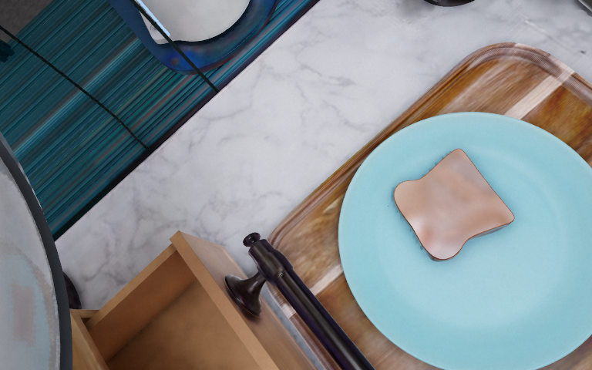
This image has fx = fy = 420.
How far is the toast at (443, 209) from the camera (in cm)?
41.5
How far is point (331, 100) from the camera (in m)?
0.52
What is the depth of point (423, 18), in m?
0.52
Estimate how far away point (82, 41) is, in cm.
67.3
